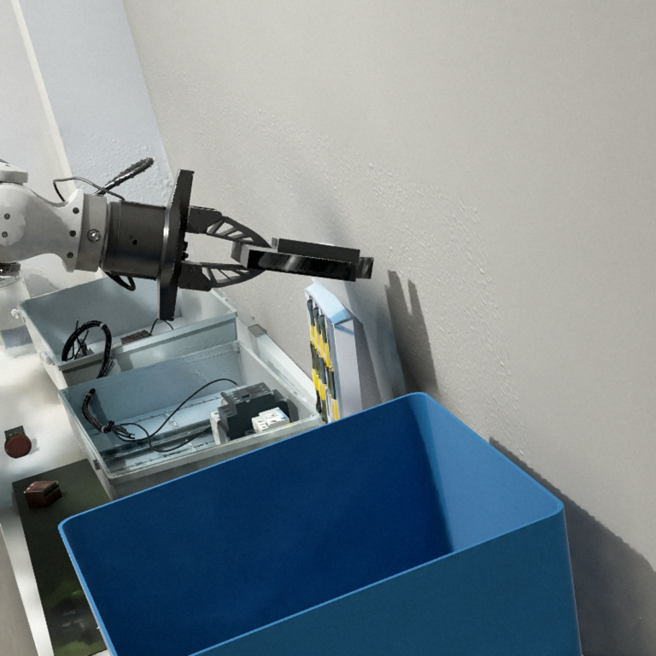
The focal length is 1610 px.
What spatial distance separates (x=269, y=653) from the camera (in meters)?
1.181

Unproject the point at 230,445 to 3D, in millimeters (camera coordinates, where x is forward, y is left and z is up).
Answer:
(1951, 119, -143)

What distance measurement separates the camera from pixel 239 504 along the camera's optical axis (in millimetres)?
1478

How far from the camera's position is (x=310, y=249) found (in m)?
1.564

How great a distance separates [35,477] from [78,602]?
40.3 centimetres

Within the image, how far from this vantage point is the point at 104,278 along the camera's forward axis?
103.63 inches

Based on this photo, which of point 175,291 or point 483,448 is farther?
point 175,291

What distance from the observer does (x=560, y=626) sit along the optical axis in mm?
1263

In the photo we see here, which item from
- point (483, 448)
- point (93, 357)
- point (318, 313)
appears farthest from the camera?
point (93, 357)

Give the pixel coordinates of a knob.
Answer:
(20,445)

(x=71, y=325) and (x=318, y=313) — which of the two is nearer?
(x=318, y=313)

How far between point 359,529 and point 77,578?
0.510 m

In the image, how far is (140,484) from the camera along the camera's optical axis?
193.0cm

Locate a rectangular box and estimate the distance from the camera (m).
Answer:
[329,302], 1.911 m

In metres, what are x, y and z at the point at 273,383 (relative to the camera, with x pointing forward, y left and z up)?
(2.154, 0.073, -0.074)

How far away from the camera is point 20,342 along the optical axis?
106.75 inches

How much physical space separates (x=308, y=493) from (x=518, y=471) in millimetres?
258

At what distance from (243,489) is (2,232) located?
0.328 meters

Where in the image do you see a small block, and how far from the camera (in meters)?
(43,496), 2.102 meters

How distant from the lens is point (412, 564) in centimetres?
154.5
